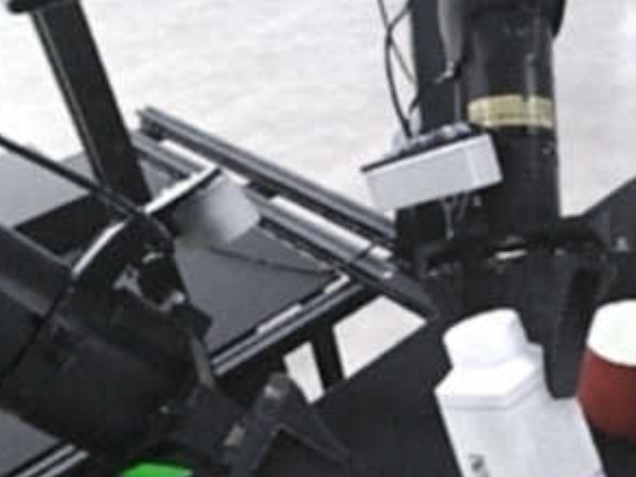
Where along the depth axis is point (x=513, y=285), counting from the camera (mm)?
841 mm
How far into the scene is point (x=372, y=237), counting from the camera (mm)?
1100 mm
How much distance separates the camera from point (x=513, y=259) (mm)?
444 mm
which is deeper point (x=400, y=326) or point (x=500, y=124)
point (x=400, y=326)
What's the camera's distance to point (x=545, y=48) (mm)?
446 mm
I want to know how far point (x=272, y=207) is from the camera. [mm]
1181 mm
dist point (x=400, y=326) to point (x=500, y=124) (mm)?
1631 mm
